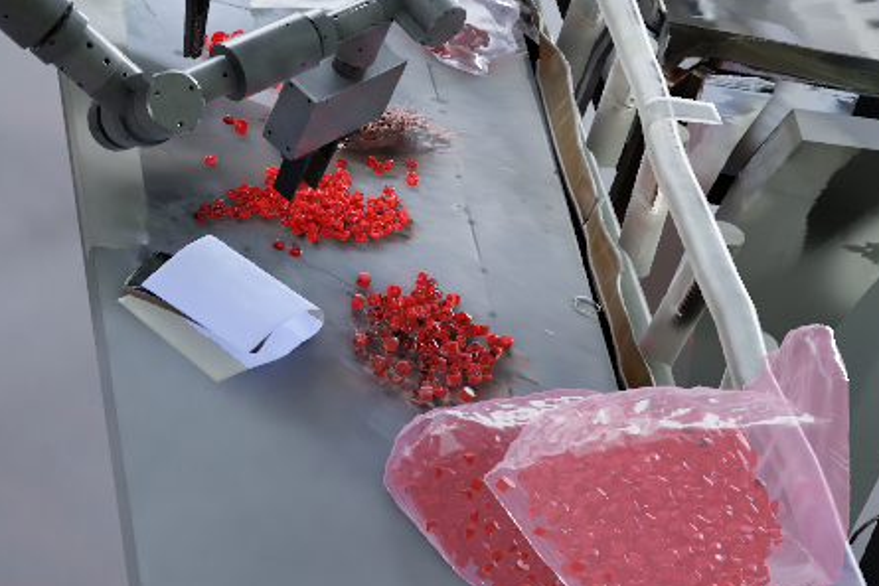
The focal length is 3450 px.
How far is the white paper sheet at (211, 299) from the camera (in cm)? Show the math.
Actual size ≈ 15.4 cm
Opposite edges: (166, 262), (281, 356)
Size in the image = sqrt((281 - 166)^2 + (356 - 262)^2) = 149 px
Depth = focal length * actual size / size in the image = 3450 * 15.4 / 149 = 356.6 cm
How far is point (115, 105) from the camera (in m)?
3.172
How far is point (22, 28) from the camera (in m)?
3.124
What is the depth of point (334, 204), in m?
3.756
